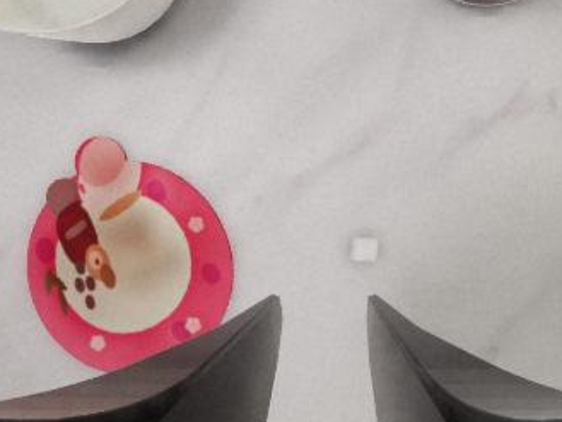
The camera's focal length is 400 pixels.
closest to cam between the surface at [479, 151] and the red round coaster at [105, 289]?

The surface at [479, 151]

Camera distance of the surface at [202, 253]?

225 mm

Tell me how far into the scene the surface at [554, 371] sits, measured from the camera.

202 mm

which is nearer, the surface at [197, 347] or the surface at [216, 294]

The surface at [197, 347]

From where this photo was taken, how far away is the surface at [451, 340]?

210 mm

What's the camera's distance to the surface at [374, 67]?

209 mm

